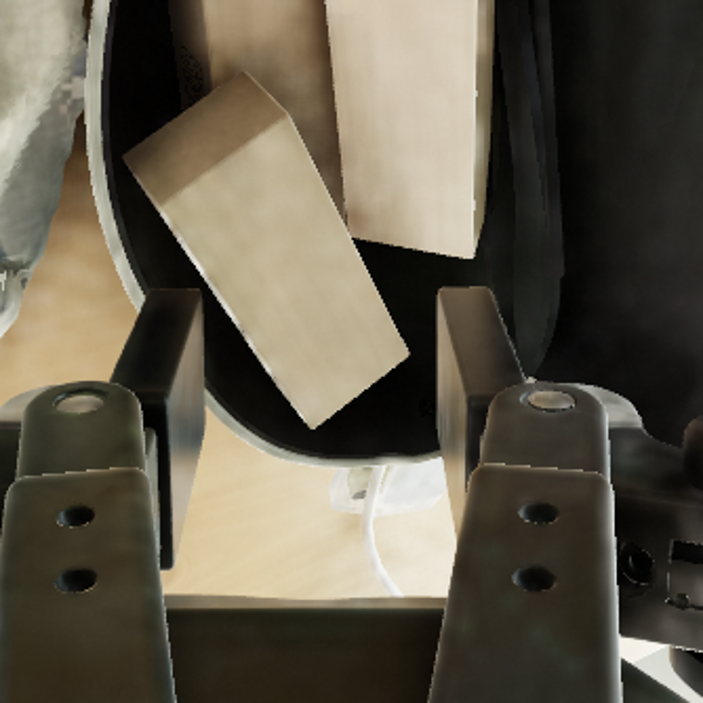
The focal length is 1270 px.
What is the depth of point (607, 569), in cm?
9.2
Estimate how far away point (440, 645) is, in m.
0.084
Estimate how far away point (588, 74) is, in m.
0.229
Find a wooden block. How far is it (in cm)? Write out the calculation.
Position in the image: (249, 253)
Endpoints: (214, 292), (336, 210)
Size in pixels = √((336 − 214)² + (292 − 210)²) = 147 px
True size ≈ 2.5 cm
Depth = focal length × true size ÷ size in pixels = 1270 × 2.5 ÷ 147 = 21.6 cm
